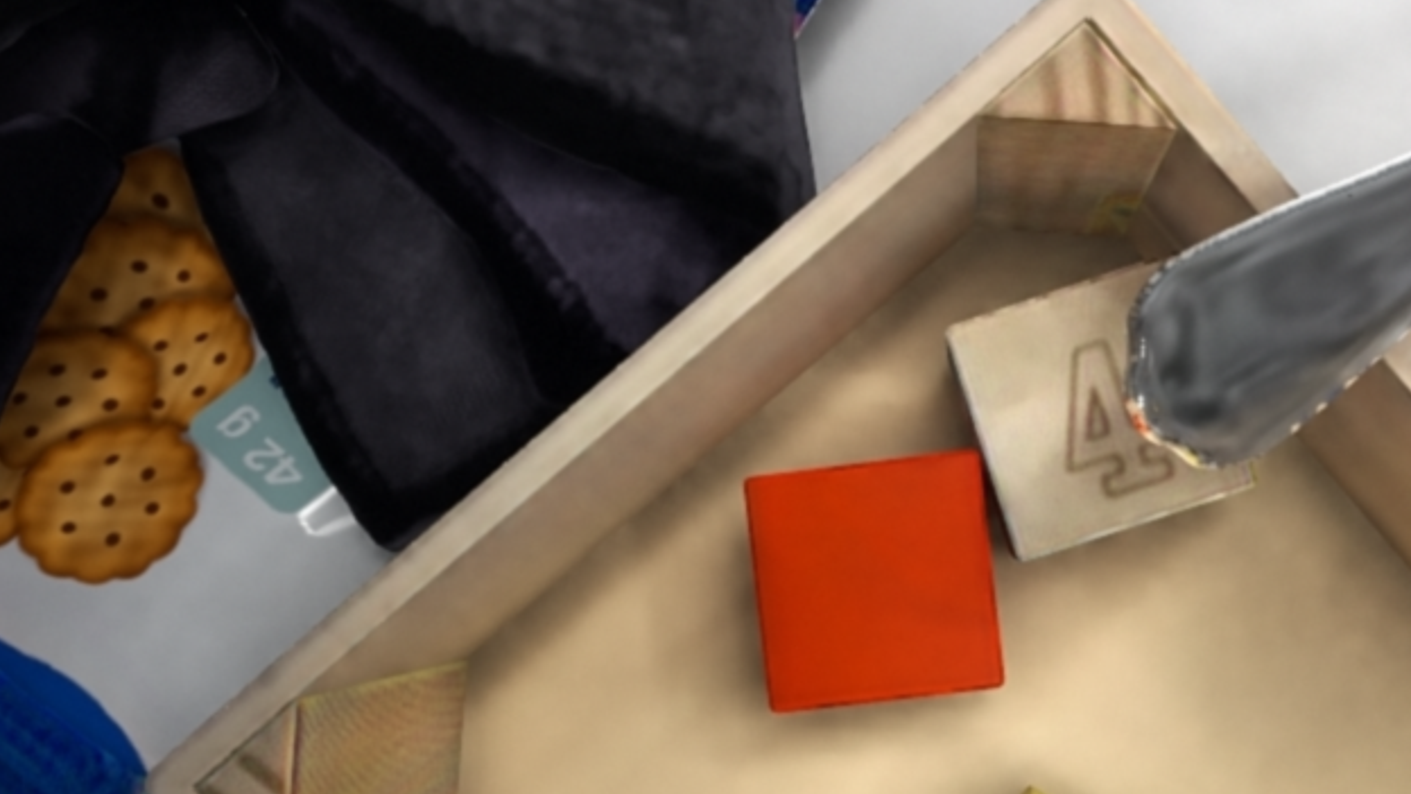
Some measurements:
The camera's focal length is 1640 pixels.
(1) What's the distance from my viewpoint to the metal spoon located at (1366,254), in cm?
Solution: About 15.3 centimeters
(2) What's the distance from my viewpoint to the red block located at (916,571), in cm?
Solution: About 19.6 centimeters
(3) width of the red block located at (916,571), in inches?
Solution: About 1.1 inches
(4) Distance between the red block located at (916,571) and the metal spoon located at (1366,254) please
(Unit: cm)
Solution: About 6.6 centimeters
